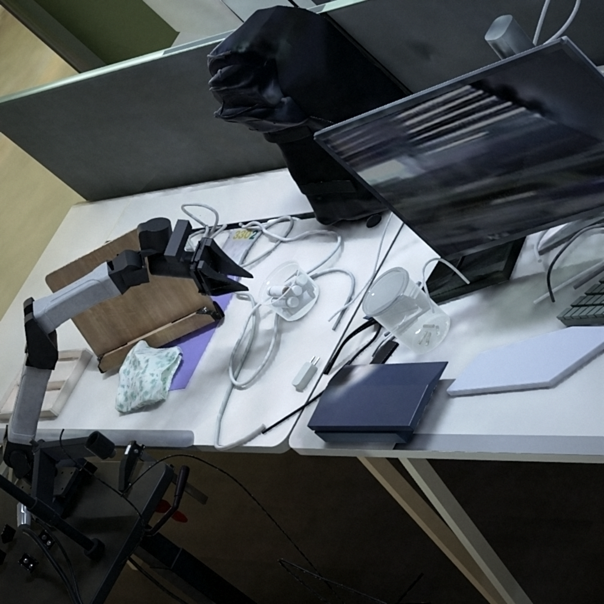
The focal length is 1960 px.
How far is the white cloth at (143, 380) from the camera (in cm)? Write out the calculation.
Physical size: about 15.1 cm
Edges: (132, 411), (156, 348)
Size in pixels = sqrt((156 - 132)^2 + (411 - 348)^2) = 67 px
Distance from the camera = focal length * physical size / size in pixels = 1960 * 15.1 / 67 = 441.7 cm
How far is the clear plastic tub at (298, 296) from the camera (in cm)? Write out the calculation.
Physical size: about 10.3 cm
Edges: (271, 309), (307, 274)
Size in pixels = sqrt((307 - 271)^2 + (309 - 274)^2) = 50 px
Distance from the camera = focal length * physical size / size in pixels = 1960 * 10.3 / 50 = 403.8 cm
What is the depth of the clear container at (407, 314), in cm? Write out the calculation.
Physical size: about 9.5 cm
Edges: (398, 339), (433, 301)
Size in pixels = sqrt((433 - 398)^2 + (339 - 301)^2) = 52 px
Distance from the camera = focal length * physical size / size in pixels = 1960 * 9.5 / 52 = 358.1 cm
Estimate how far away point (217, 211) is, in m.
4.687
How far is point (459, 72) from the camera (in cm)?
386.6
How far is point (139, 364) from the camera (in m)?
4.351
